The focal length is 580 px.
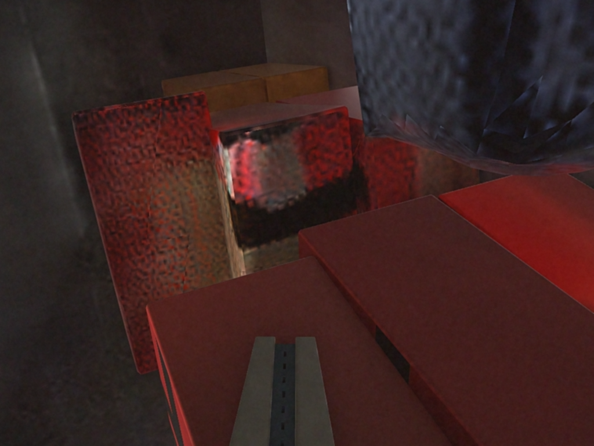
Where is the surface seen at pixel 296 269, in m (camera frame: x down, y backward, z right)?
(0.015, -0.185, 0.000)

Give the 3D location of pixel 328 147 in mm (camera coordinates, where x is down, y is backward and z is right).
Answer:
(-33, -255, 14)

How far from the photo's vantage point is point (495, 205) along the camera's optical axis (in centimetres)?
20.9

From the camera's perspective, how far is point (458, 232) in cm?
19.6

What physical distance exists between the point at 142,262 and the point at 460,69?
8.11 inches

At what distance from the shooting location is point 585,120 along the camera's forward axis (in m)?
0.075

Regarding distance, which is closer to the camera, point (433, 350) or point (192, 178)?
point (433, 350)

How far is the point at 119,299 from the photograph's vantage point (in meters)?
0.260

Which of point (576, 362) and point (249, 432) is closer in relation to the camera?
point (249, 432)

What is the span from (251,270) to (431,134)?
6.87 inches

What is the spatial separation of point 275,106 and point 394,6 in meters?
0.236

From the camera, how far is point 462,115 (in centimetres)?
8.0

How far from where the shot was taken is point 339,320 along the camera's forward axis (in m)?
0.167

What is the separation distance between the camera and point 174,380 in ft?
0.493

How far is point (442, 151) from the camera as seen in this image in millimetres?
95

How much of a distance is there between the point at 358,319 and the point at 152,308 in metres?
0.060

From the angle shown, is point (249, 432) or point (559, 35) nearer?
point (559, 35)
